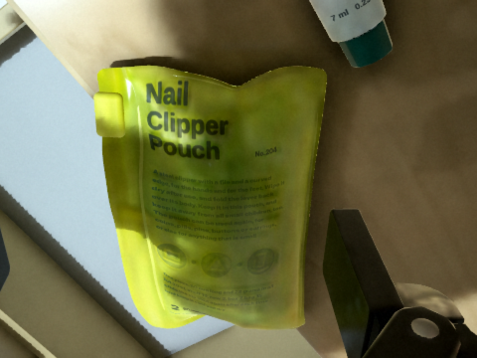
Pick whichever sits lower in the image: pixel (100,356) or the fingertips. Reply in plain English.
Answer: Pixel (100,356) is lower in the image.
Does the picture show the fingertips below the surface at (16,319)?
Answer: No.
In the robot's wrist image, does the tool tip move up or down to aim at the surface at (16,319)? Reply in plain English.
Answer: To line up on the surface at (16,319), the camera view shows the gripper should go down.
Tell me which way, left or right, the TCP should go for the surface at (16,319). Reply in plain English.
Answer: The surface at (16,319) is positioned to the gripper's left.
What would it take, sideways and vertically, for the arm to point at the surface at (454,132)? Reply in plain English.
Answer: The end effector points straight at the surface at (454,132) after shifting 8.4 cm to the right and 2.0 cm up.
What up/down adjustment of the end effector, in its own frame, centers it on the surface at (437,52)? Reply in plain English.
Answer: According to the wrist camera, the surface at (437,52) sits relative to the claw's center line at 4.3 cm up.
